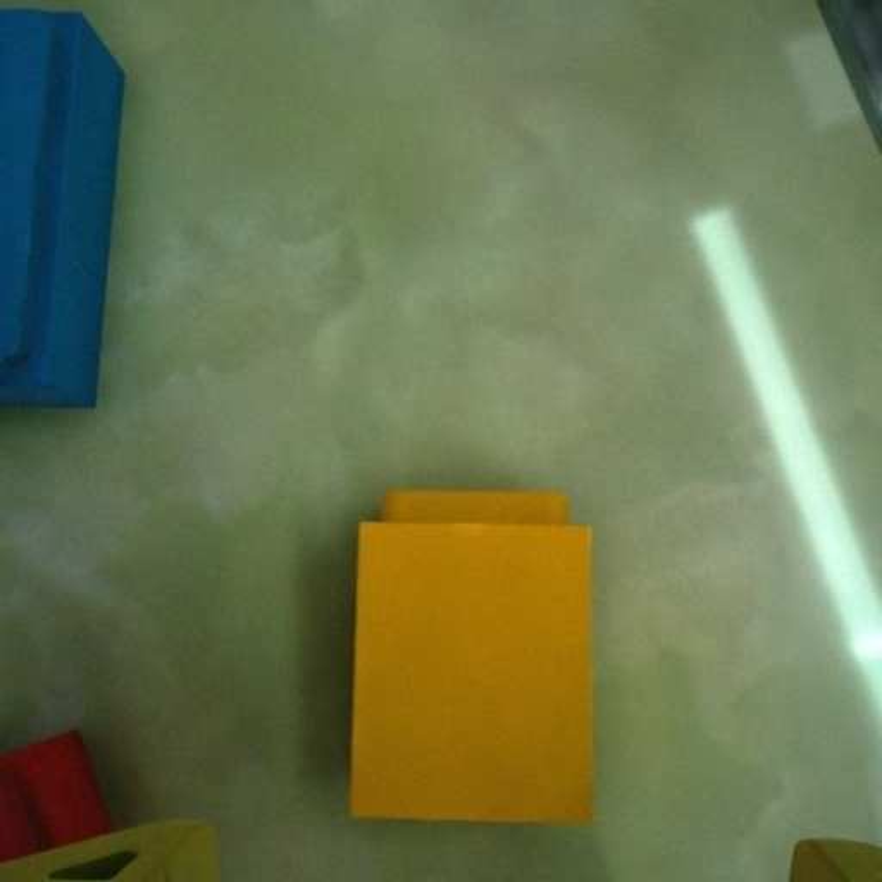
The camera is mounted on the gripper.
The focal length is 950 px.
The planar move that aligns the end effector with pixel (88,169) is 7 centimeters left and 6 centimeters up.
The horizontal offset in the image from the tool tip to pixel (40,414) is 8 centimeters left.
To aim directly at pixel (40,414), the end effector must shift, in its own camera frame, up.
